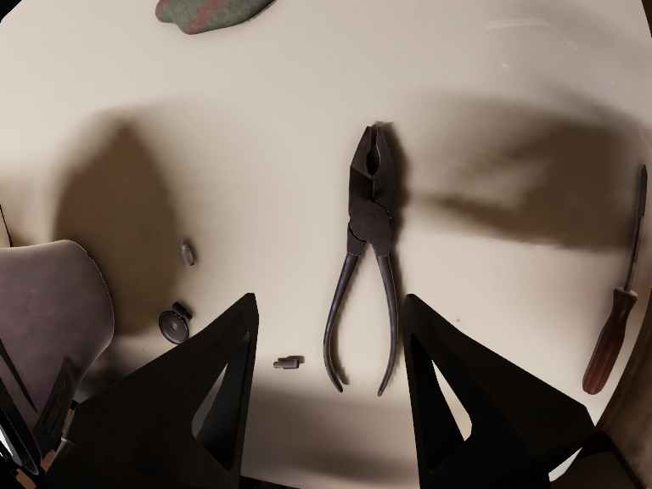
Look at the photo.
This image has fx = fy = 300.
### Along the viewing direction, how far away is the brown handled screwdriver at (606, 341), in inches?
6.1

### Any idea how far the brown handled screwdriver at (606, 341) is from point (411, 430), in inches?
6.9

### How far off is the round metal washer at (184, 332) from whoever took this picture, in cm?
21.8

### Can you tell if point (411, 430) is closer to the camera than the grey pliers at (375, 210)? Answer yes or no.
No

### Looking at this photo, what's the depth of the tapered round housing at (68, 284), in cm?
18.5

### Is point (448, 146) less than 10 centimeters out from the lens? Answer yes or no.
No

